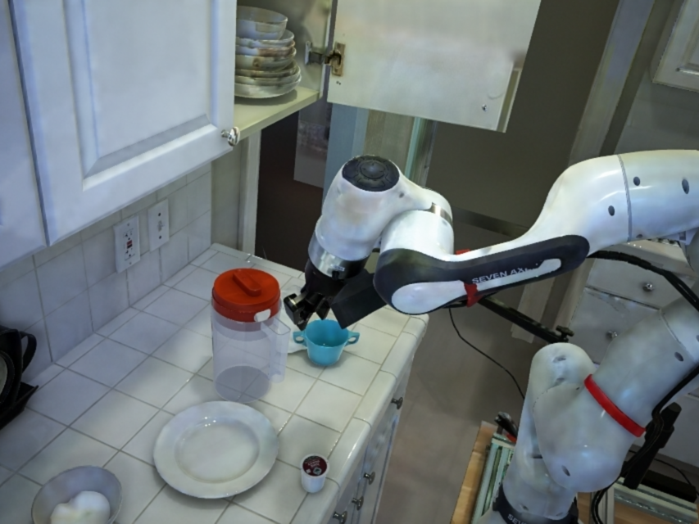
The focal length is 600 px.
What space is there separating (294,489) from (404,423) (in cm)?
147.9

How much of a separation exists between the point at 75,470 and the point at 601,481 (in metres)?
0.772

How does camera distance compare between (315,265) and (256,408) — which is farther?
(256,408)

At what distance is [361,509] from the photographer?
152.0 centimetres

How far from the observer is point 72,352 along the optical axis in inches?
48.88

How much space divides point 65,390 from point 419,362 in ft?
6.086

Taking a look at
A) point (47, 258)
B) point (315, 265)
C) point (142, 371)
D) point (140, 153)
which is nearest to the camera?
point (140, 153)

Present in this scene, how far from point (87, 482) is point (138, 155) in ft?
1.724

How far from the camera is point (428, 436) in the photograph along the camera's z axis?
2.401 m

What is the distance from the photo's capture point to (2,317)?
1053mm

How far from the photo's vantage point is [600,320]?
2.182 meters

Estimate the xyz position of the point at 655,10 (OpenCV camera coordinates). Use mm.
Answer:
(1125, -927, 2201)

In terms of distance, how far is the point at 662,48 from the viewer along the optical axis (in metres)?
2.053

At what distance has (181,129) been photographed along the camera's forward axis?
0.863 m

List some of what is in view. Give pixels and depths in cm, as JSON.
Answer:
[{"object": "teal blue cup", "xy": [328, 338], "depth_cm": 134.8}, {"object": "clear plastic container", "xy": [248, 354], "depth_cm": 111.0}, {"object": "white plate", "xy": [208, 454], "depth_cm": 105.4}]

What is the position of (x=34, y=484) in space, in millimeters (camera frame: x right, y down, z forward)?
(-507, 358, 976)

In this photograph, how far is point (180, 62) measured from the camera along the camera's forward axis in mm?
808

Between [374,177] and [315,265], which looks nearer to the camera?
[374,177]
